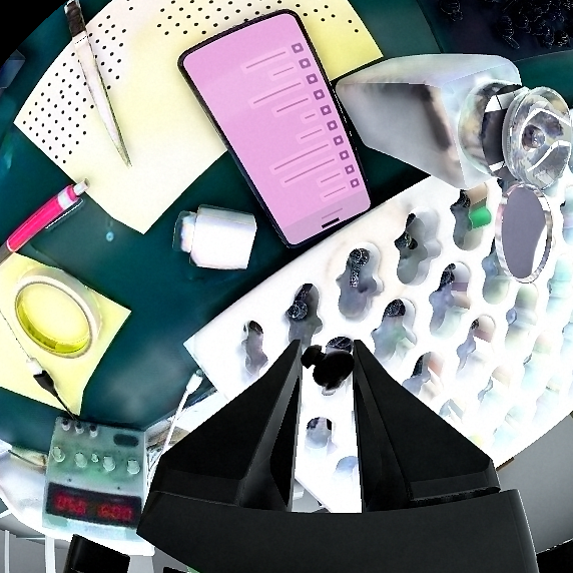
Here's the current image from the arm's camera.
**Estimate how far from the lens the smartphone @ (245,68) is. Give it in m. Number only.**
0.136

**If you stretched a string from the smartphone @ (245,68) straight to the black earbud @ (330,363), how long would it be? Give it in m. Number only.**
0.168

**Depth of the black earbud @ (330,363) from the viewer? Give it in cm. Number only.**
10.0

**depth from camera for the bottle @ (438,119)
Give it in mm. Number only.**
87

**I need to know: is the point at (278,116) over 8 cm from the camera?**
yep

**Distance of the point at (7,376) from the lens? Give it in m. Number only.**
0.223

